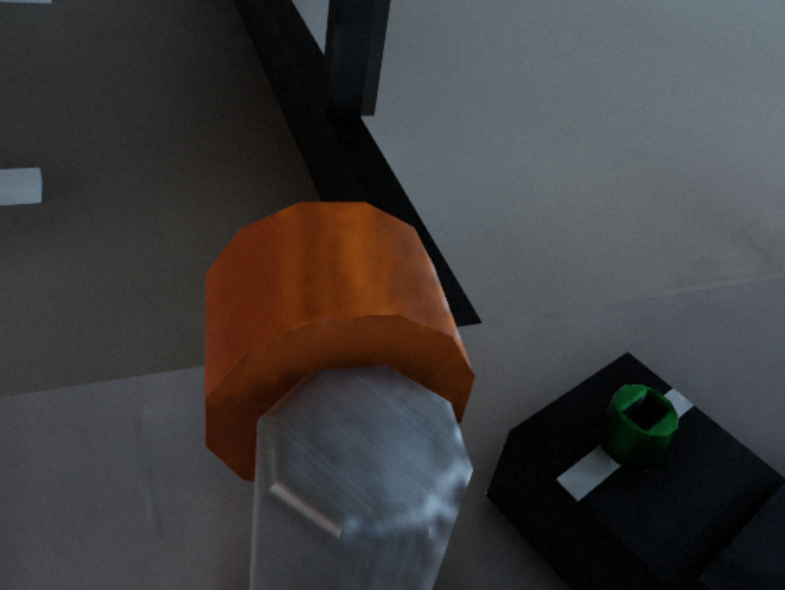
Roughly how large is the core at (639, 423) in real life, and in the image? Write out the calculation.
True span: about 1.8 cm
Edge pixels: (619, 464), (656, 390)
Apparent span = sqrt((656 - 619)^2 + (464 - 390)^2) = 83 px
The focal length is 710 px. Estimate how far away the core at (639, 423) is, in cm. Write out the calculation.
Depth = focal length * true span / apparent span = 710 * 1.8 / 83 = 15.4 cm
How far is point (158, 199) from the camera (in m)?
1.43
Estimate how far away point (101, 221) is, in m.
1.34
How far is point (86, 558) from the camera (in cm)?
14.0
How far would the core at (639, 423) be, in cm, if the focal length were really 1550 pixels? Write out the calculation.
Depth = focal length * true span / apparent span = 1550 * 1.8 / 83 = 33.6 cm
